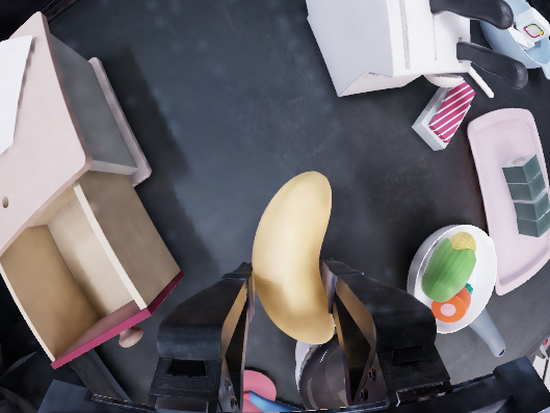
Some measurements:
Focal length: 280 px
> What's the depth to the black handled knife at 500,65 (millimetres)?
106 millimetres
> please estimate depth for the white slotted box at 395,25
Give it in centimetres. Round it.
12 centimetres
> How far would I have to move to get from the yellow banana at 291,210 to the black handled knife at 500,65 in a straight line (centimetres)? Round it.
15 centimetres
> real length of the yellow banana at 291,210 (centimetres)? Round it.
8 centimetres
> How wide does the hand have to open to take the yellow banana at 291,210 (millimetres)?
32 millimetres
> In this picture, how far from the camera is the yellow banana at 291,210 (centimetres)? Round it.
13 centimetres
